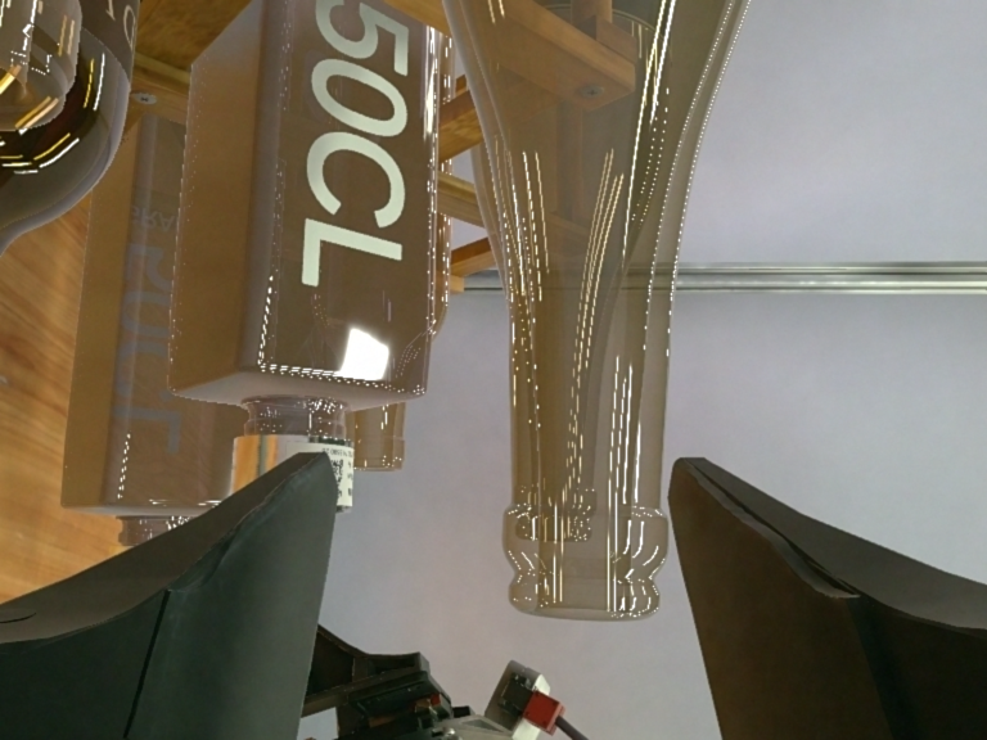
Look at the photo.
Query: Hey, is the hand aimed at the clear wine bottle seen at (599, 302) to within about 1 cm? Return JSON.
Result: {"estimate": false}
Query: How much reach is still needed along the approach axis to get level with point (5, 563)? (Unit: centimetres) Return JSON.
Result: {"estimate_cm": 8.4}
Query: Please say distance from gripper finger tip until point (14, 418). (Unit: centimetres) Return JSON.
Result: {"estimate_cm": 28.2}
Query: Relative to my gripper, is point (4, 258) on the left or the right? Return JSON.
Result: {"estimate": "left"}
Query: From the tips of the fingers, how far forward along the approach axis is point (4, 258)? (Unit: centimetres) Return JSON.
Result: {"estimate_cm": 17.5}
Query: What's the approach distance from the fingertips to the clear wine bottle seen at (599, 302)? (Unit: centimetres) Return JSON.
Result: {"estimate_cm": 2.7}
Query: Should the TCP slide left or right to align with point (5, 563)? Return JSON.
Result: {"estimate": "left"}
